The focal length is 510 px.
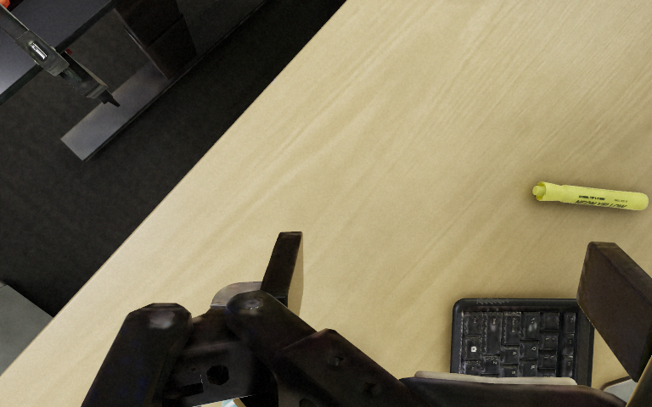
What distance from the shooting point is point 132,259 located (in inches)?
17.30

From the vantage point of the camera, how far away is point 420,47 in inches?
18.56

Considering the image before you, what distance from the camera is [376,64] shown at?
0.465 meters

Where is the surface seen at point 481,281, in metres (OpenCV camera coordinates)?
(0.154, 0.077, 0.499)

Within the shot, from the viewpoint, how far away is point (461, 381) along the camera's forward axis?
0.095 meters

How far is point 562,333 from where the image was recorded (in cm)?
49.2

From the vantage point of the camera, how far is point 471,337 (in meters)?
0.482

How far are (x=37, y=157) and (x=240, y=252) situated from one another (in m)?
0.886

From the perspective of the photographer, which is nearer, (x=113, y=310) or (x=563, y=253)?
(x=113, y=310)

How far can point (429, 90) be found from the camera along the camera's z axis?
476mm

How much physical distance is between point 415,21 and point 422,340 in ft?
0.995

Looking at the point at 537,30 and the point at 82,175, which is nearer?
the point at 537,30

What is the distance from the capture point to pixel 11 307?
1051 mm

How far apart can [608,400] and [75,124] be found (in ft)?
4.023

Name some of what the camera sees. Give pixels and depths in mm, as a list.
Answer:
- yellow highlighter (604, 195): 496 mm

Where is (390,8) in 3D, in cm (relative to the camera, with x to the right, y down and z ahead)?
(5.9, -17.9, 46.4)

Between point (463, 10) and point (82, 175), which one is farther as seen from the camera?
point (82, 175)

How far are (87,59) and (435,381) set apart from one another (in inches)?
48.16
